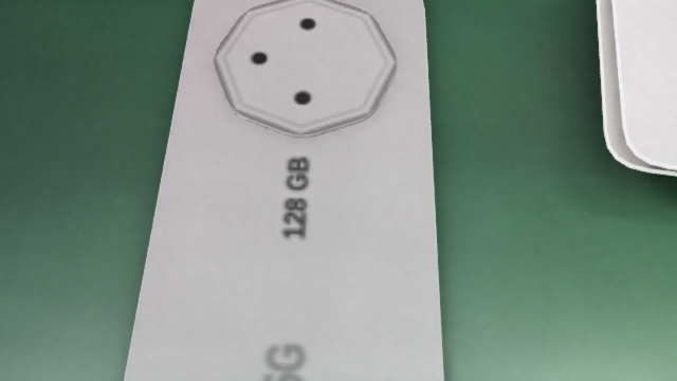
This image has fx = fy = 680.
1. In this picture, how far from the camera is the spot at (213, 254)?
Looks like 17.6 centimeters.
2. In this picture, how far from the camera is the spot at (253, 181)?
Looks like 18.7 centimeters.
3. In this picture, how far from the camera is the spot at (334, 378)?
Looks like 16.0 centimeters.
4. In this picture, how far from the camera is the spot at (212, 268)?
Looks like 17.4 centimeters.
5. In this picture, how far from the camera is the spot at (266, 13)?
Looks like 21.8 centimeters.
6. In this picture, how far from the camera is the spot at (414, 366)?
Looks like 16.2 centimeters.
